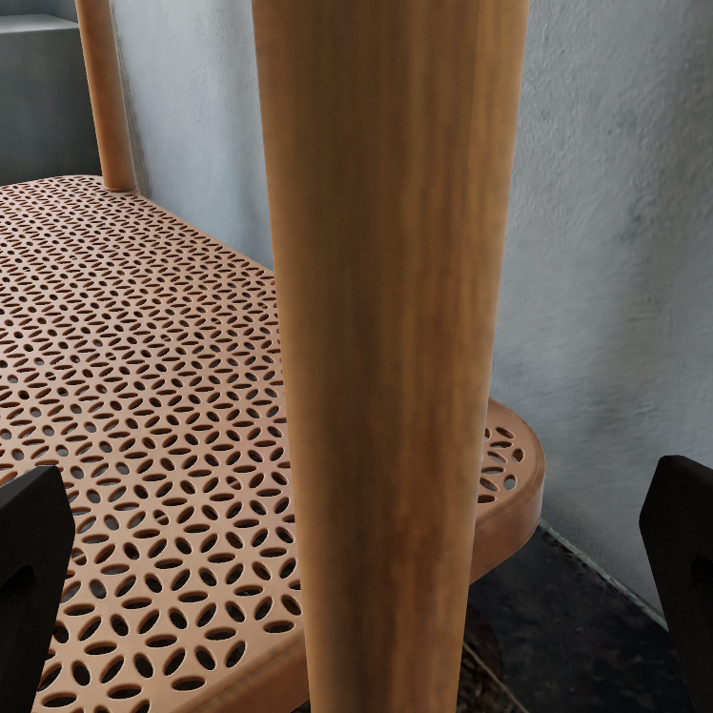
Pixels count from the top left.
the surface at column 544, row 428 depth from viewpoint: 53 cm.
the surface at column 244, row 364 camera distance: 51 cm.
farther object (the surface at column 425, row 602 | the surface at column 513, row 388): The surface at column 513, row 388.
